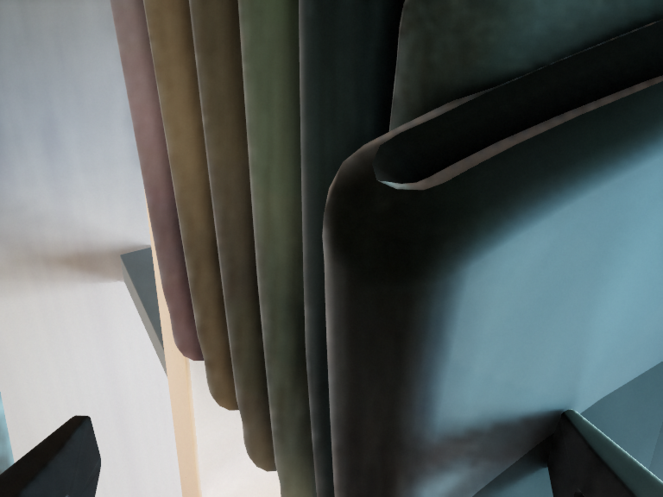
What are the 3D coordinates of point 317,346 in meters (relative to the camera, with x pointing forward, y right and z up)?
(0.121, -0.003, -0.017)

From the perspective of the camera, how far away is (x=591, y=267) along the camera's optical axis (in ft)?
0.300

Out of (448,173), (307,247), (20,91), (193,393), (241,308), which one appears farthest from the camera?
(20,91)

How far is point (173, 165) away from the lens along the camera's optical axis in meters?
0.135

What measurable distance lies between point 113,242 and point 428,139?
1.036 meters

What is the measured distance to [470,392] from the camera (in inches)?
3.49

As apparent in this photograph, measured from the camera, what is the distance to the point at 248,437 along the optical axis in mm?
172

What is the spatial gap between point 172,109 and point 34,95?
0.836 m

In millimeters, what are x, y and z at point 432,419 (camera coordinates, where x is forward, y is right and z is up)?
(85, 13, -21)

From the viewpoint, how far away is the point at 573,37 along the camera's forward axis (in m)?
0.078

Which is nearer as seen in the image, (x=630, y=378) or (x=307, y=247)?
(x=307, y=247)

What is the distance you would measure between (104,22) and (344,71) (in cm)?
86.6

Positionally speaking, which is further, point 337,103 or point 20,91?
point 20,91

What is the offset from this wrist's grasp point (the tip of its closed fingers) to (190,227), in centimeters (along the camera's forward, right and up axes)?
(0.7, -2.7, 4.1)

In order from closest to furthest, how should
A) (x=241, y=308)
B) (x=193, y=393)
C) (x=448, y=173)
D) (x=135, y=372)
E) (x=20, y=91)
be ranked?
(x=448, y=173) < (x=241, y=308) < (x=193, y=393) < (x=20, y=91) < (x=135, y=372)

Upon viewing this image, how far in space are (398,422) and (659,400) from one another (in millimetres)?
100

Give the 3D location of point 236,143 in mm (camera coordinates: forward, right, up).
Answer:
(116, -16, 18)

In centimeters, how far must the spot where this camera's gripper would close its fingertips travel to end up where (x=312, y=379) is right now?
1.4

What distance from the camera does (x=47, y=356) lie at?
43.53 inches

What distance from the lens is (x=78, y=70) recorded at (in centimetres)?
87.6

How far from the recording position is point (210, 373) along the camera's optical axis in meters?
0.173

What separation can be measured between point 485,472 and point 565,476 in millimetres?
18

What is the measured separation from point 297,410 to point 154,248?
80 mm

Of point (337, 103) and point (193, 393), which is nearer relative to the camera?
point (337, 103)

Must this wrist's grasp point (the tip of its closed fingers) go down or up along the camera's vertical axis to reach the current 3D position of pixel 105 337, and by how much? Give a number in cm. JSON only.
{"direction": "down", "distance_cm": 11.2}

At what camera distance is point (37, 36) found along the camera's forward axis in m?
0.831

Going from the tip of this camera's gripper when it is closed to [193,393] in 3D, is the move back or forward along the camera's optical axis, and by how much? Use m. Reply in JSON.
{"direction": "forward", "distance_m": 0.076}
